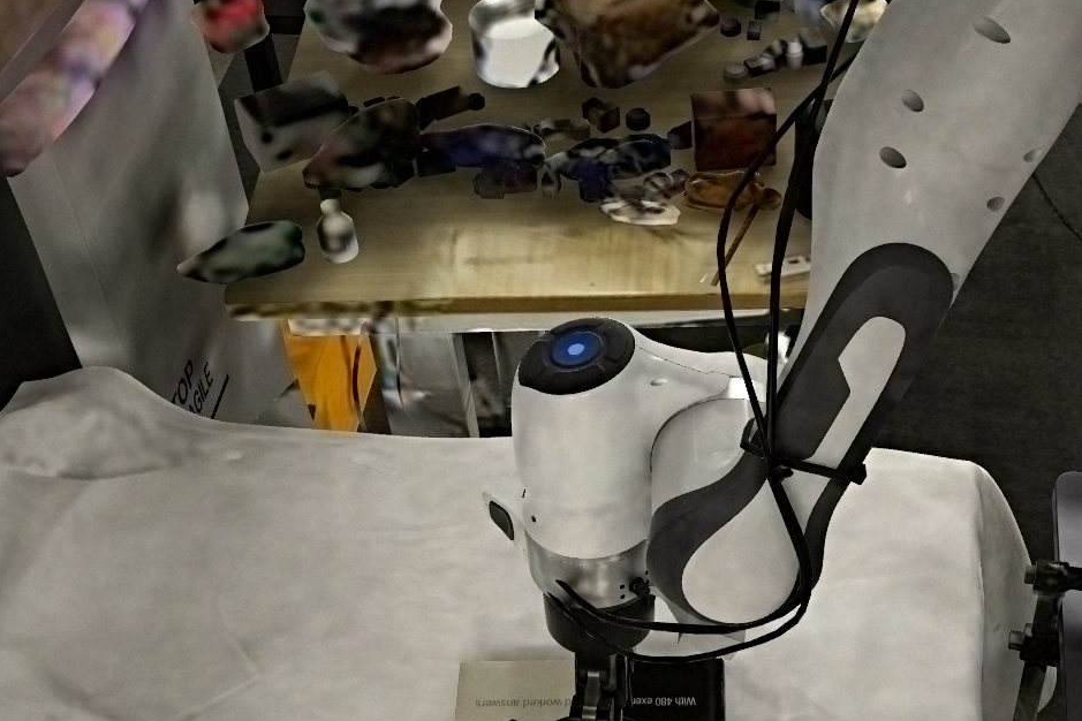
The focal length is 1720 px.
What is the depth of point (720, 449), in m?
0.98
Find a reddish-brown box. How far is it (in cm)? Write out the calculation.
Position in the image: (724, 131)
Edges: (691, 132), (776, 125)
Size in the image = √((776 − 691)² + (132 − 125)²) = 85 px
Physical size ≈ 8.5 cm
Distance from the camera = focal length × physical size / size in the image = 1720 × 8.5 / 85 = 172.0 cm
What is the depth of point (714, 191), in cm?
168.9
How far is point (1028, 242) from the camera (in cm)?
288.6
